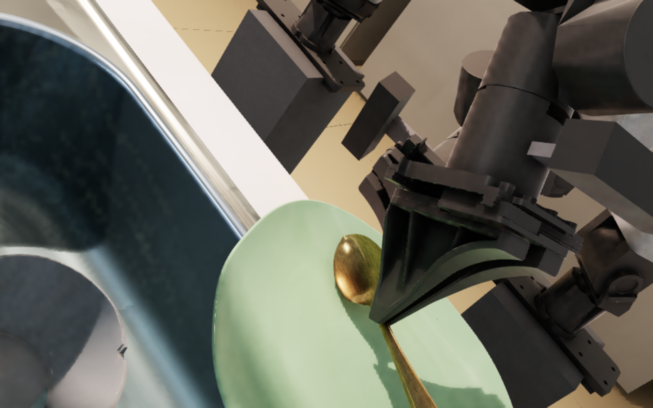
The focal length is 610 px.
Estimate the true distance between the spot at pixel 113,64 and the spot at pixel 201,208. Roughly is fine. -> 17 centimetres
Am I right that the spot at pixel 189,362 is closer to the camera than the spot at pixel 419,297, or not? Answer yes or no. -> no
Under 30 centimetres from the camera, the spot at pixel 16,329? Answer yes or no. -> no
